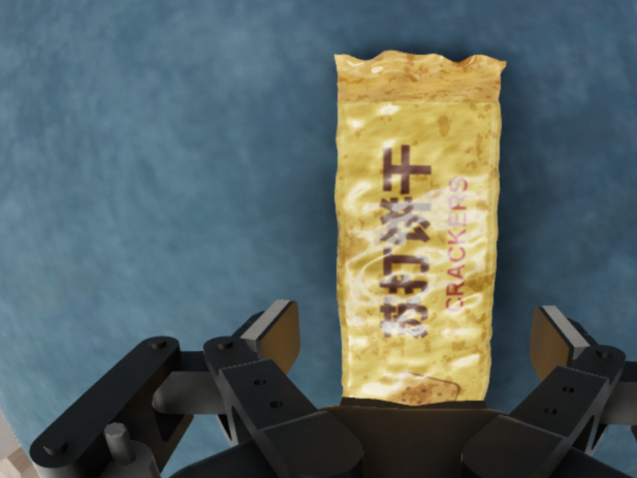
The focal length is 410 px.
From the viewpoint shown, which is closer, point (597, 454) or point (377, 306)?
point (377, 306)

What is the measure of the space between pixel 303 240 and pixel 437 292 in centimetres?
6.9

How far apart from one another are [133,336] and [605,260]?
0.249 meters

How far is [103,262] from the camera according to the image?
214 mm

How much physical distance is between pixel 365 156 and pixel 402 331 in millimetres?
62

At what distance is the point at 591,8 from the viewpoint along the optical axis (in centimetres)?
12.8

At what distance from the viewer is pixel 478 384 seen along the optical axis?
0.136 meters

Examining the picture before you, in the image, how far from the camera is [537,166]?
0.149 m

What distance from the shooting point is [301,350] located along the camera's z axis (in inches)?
7.55

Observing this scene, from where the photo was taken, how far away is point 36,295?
23.9cm

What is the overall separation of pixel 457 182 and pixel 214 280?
0.126 m

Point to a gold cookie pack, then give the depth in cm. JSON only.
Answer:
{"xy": [416, 136], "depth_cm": 12.5}

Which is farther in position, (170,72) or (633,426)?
(170,72)

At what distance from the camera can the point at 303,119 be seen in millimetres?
170

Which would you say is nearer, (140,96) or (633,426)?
(633,426)

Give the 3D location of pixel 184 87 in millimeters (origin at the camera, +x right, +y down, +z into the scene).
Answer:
(-68, -70, 181)

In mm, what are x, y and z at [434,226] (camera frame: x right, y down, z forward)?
(38, -4, 130)

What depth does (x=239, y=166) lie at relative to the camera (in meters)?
0.181
